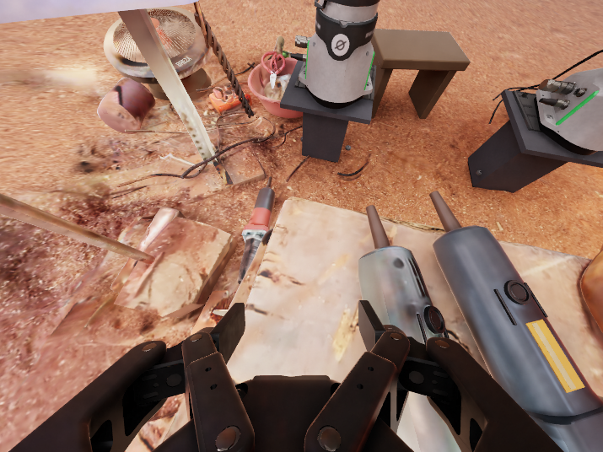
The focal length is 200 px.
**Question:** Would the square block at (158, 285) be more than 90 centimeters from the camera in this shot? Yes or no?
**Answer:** no

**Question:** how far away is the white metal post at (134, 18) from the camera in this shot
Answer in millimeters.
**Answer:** Somewhere near 334 millimeters.

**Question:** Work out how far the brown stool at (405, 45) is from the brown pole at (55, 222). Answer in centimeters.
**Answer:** Around 97.7 centimeters, point to point.

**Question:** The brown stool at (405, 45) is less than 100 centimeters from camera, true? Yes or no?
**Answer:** yes

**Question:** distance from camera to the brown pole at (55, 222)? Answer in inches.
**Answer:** 10.6 inches from the camera.

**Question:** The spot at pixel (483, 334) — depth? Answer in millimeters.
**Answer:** 183 millimeters from the camera.

